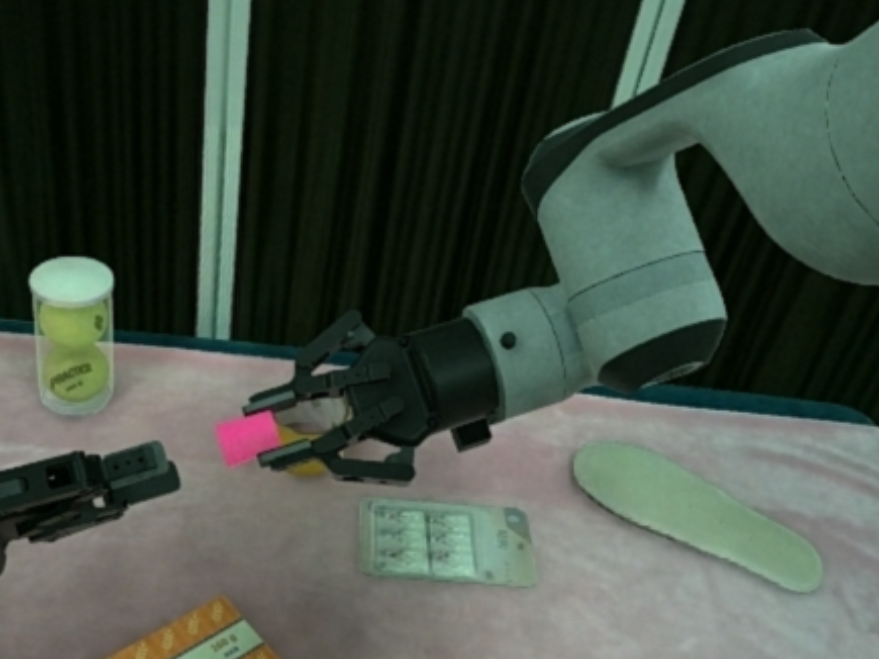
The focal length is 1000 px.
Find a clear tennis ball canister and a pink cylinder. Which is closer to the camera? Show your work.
Clear tennis ball canister: at (87, 338), depth ≈ 99.5 cm
Pink cylinder: at (247, 439), depth ≈ 68.8 cm
Depths: 68.8 < 99.5
Closer to the camera: pink cylinder
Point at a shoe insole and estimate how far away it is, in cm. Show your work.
Location: (637, 494)
Opposite edges: (576, 454), (822, 577)
Apparent span = √((822 − 576)² + (577 − 454)²) = 275 px
True span ≈ 27.8 cm
Distance = focal length × true span ÷ apparent span = 1000 × 27.8 ÷ 275 = 101.1 cm
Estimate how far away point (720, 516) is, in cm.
106.3
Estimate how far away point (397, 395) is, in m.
0.712
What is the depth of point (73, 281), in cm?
99.2
